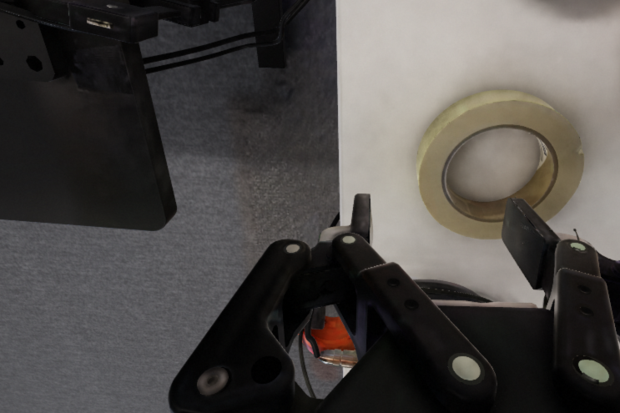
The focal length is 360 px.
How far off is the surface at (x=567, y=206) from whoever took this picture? 29.9 centimetres
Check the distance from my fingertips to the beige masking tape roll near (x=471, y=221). 12.4 centimetres
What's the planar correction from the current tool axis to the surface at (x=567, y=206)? 13.5 centimetres to the right, 5.7 centimetres down
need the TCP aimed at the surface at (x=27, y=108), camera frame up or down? Up
